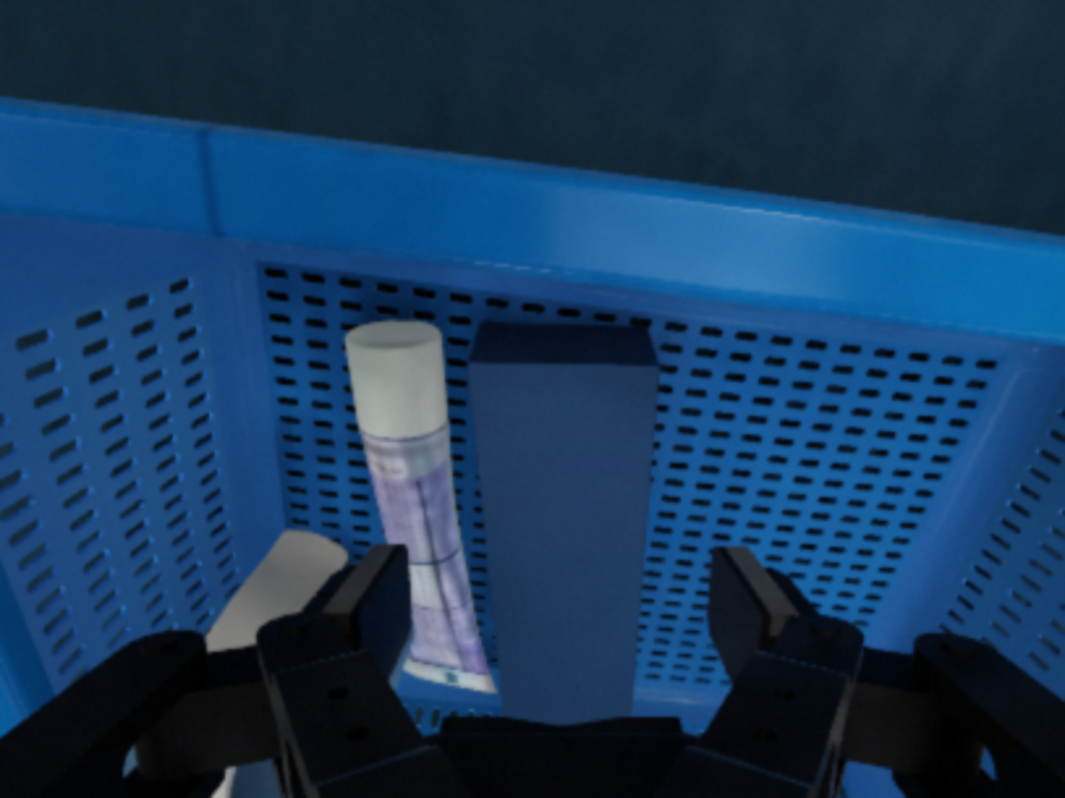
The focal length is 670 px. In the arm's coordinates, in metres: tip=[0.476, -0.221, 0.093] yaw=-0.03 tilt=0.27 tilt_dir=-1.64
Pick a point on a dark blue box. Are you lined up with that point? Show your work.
Dark blue box: at (561, 501)
Going straight down, the gripper lands at: (562, 453)
Gap right in the picture ≈ 0.000 m
Gap up in the picture ≈ -0.018 m
Picture right, in the arm's axes = (cos(yaw), sin(yaw)) = (cos(-0.03), sin(-0.03)) = (1.000, -0.030)
Picture up, in the arm's axes = (-sin(yaw), cos(yaw)) = (0.030, 1.000)
Move = gap right × picture right + gap up × picture up = 0.000 × (1.000, -0.030) + (-0.018) × (0.030, 1.000) = (-0.001, -0.018) m
Target = tip + move = (0.476, -0.221) + (-0.001, -0.018) = (0.475, -0.239) m
Distance to move = √((-0.001)² + (-0.018)²) = 0.018 m
Lined up (within 0.02 m)? 0.018 < 0.02, so yes
